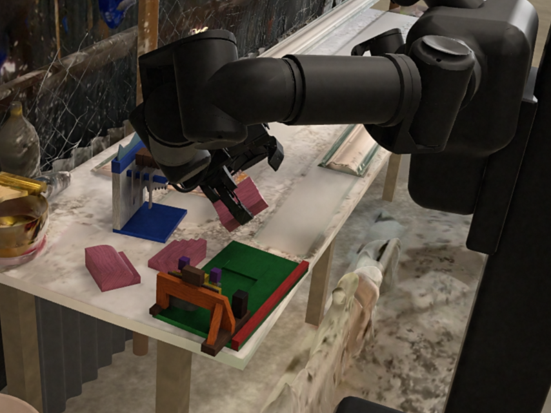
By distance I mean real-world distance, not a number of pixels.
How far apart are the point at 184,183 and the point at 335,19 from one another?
191.7 centimetres

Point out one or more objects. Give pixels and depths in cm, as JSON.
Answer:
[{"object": "white molding", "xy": [311, 31], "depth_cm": 280.7}, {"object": "ovolo moulding length", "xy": [104, 267], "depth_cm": 131.1}, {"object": "cloudy bottle", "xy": [20, 134], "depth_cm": 151.0}, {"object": "paint brush", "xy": [9, 182], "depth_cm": 141.8}]

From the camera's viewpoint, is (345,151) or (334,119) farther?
(345,151)

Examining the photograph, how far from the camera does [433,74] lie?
3.080ft

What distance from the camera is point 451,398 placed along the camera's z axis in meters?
1.39

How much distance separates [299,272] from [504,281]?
369mm

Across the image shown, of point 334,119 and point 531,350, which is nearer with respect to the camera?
point 334,119

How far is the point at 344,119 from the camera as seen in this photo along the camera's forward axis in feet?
2.98

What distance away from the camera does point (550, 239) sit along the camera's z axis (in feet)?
3.88

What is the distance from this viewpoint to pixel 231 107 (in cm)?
84.8

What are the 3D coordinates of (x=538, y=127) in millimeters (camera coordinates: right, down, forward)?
(394, -119, 1113)

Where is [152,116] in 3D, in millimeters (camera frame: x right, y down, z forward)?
(-152, -111, 924)

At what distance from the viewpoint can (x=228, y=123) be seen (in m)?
0.85

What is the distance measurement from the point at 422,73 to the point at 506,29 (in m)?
0.18

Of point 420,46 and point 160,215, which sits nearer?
point 420,46

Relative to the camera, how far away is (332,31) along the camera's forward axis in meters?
2.89

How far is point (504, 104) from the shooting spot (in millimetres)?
1066

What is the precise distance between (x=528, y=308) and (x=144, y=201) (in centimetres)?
80.0
